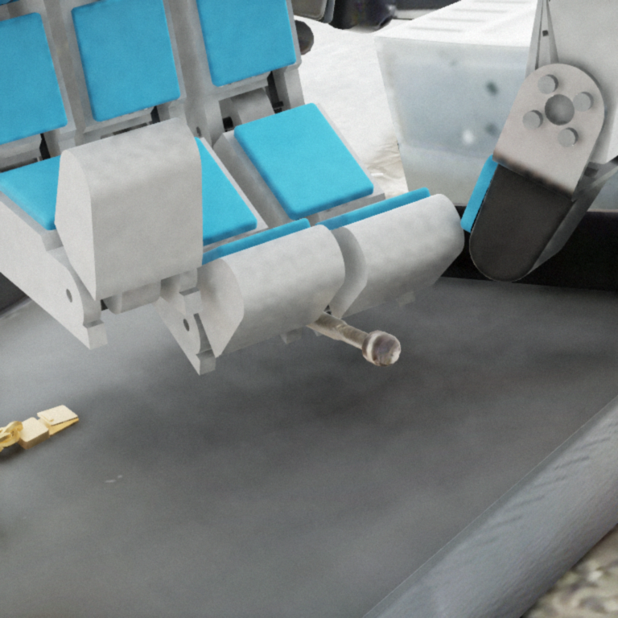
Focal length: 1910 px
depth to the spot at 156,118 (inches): 18.2
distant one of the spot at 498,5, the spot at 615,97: spot at 498,5
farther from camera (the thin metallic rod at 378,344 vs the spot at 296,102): spot at 296,102
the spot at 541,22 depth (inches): 15.2
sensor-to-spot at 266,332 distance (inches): 16.4
